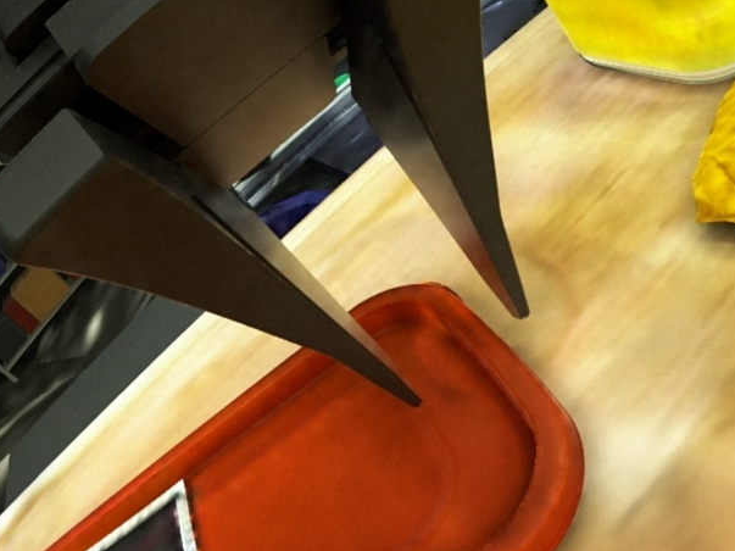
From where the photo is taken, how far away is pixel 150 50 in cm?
7.6

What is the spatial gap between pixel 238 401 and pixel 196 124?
12.6 centimetres

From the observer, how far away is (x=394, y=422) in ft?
0.582

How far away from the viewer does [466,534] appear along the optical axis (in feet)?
0.454

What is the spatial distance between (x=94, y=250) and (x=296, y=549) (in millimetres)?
117

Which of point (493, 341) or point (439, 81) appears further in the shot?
point (493, 341)

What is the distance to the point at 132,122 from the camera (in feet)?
0.356

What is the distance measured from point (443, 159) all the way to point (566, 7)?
0.155 meters

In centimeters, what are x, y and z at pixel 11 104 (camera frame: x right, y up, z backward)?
(-5.2, 2.5, -7.6)

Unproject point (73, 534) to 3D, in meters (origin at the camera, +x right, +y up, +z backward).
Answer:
(-0.119, -0.105, -0.212)

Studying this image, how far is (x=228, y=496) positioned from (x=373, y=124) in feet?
0.428

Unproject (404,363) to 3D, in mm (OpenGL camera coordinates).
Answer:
(12, -28, -193)

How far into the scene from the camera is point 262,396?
210 millimetres

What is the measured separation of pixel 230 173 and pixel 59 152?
0.090 metres

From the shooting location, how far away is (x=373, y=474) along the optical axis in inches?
6.60

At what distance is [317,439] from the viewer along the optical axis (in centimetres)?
19.1

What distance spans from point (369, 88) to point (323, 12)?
0.088 ft

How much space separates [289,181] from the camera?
0.640 m

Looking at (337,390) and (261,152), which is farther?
(337,390)

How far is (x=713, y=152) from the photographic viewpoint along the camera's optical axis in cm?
15.4

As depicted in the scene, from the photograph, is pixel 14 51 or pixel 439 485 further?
pixel 439 485

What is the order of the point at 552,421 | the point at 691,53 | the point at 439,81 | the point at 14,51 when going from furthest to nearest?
the point at 691,53
the point at 552,421
the point at 439,81
the point at 14,51

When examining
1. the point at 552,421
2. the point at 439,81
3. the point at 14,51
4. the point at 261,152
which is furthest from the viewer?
the point at 261,152
